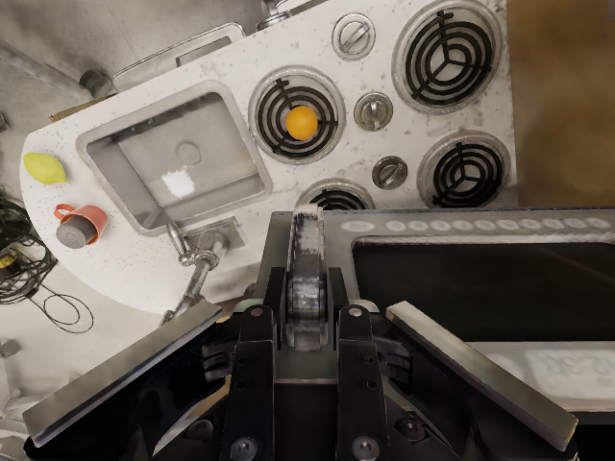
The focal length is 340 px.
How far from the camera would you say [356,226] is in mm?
260

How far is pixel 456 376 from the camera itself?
10.0cm

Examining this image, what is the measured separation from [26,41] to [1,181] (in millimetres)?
489

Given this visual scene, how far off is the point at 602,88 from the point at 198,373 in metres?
0.388

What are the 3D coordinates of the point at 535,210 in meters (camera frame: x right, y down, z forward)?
(0.181, -0.016, 0.272)

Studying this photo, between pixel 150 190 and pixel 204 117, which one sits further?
pixel 150 190

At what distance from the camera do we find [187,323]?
0.111 m

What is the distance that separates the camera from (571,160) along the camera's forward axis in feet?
1.227

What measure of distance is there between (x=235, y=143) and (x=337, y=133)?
183 millimetres

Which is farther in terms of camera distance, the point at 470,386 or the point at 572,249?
the point at 572,249

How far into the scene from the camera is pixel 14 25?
35.74 inches

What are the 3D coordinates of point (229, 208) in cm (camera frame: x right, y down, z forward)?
(-12.6, -3.5, 55.1)

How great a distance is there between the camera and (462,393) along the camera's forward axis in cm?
9.5

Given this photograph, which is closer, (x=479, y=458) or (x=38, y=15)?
(x=479, y=458)

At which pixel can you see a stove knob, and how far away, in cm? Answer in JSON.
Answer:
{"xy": [354, 40], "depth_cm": 40.8}

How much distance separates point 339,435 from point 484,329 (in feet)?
0.457

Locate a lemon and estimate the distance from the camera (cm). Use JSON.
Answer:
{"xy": [48, 169], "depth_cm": 48.8}

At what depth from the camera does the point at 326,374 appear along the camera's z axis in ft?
0.498

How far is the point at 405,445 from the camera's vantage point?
0.078 meters
